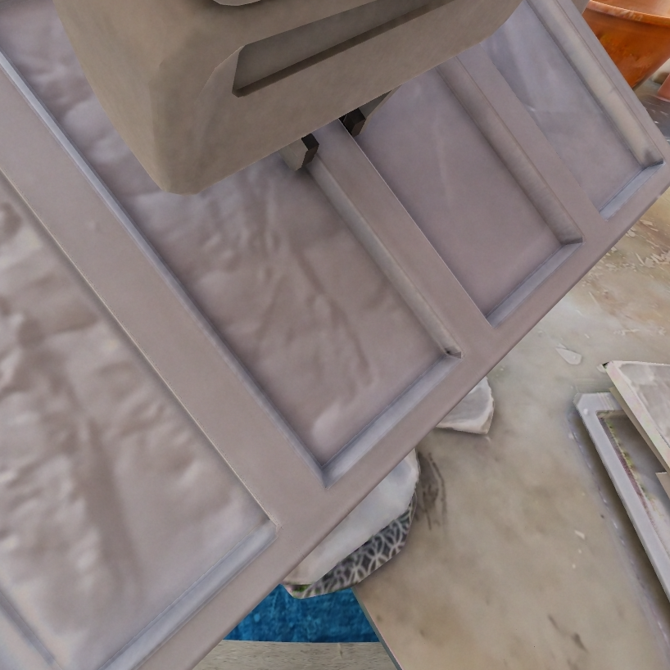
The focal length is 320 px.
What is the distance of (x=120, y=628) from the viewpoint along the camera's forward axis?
143mm

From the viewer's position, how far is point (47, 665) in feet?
0.442

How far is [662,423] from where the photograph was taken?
29.4 cm

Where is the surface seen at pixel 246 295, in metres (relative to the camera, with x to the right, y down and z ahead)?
(-0.049, -0.022, 0.171)

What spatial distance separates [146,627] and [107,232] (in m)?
0.180

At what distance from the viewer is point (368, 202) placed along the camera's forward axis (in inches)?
7.14

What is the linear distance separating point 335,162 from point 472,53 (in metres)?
0.142

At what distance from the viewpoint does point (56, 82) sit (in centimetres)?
15.9

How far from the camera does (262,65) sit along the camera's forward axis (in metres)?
0.087

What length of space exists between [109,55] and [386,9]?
86 millimetres

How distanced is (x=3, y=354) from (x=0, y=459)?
4.6 cm

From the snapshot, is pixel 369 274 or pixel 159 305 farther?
pixel 369 274

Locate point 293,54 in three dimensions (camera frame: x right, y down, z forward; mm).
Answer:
(-13, -84, 91)

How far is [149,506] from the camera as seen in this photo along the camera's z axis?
150 mm

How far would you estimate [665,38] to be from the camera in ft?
2.547

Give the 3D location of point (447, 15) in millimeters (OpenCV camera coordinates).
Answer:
(44, -126, 121)

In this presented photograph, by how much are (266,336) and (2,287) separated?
0.122 meters

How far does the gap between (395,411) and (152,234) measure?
0.160m

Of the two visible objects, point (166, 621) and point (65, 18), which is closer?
point (65, 18)

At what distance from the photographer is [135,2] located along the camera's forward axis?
57mm

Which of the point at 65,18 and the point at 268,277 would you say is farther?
the point at 268,277
